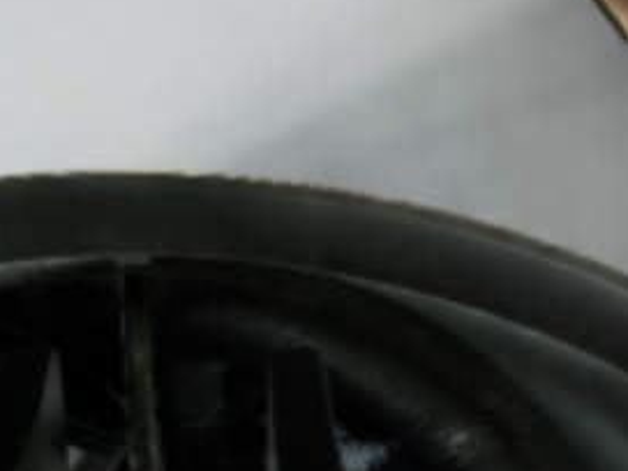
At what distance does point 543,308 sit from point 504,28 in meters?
0.12

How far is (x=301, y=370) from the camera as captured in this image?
13.0 centimetres

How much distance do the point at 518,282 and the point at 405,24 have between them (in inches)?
4.44

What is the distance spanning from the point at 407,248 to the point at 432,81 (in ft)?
0.37

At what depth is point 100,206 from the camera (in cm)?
7.7

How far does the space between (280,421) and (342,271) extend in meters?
0.04

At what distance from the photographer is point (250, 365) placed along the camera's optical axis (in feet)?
0.60

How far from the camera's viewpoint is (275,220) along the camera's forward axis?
79 mm

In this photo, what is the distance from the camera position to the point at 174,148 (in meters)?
0.18

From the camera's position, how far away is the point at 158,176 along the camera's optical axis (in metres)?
0.08

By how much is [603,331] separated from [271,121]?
0.11m

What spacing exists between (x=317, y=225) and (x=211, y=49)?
0.364ft

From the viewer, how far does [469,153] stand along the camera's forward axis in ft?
0.62

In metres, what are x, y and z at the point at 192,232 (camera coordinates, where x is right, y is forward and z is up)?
(-0.009, 0.079, 0.000)

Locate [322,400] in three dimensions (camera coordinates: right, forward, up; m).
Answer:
(0.001, 0.124, -0.018)

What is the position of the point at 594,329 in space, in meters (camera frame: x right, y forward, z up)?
(0.020, 0.082, -0.007)

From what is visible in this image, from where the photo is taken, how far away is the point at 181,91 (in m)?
0.18

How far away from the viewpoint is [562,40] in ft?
0.62
